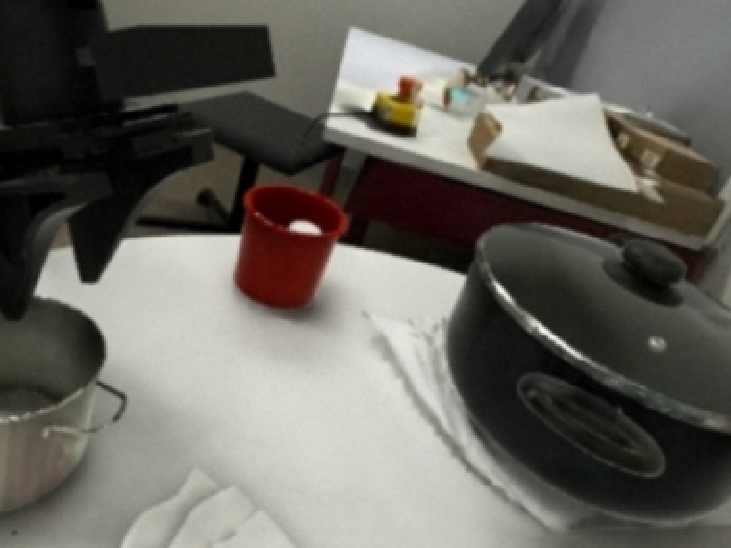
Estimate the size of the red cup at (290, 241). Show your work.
Real size ≈ 11.5 cm
Opposite edges: (279, 309), (299, 188)
Size in pixels = √((299 − 279)² + (309 − 188)²) = 123 px
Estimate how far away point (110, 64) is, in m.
0.222
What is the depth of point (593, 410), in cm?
32.4
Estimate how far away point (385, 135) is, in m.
1.147
